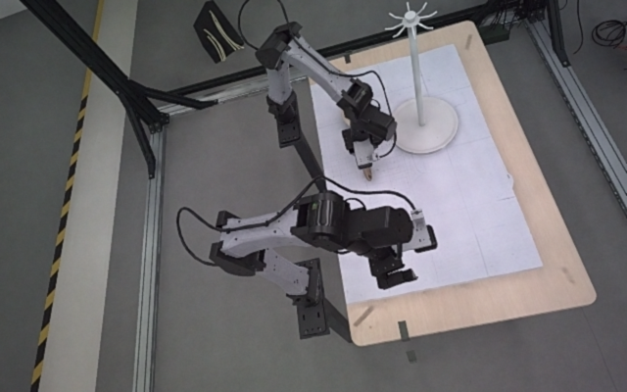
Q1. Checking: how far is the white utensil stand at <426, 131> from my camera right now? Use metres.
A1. Maybe 1.31 meters.

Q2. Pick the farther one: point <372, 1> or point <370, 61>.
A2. Point <372, 1> is the more distant one.

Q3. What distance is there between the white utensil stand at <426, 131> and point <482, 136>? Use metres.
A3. ~0.16 meters

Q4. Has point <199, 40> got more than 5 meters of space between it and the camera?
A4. No

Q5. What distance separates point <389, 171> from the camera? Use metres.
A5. Roughly 1.30 meters.

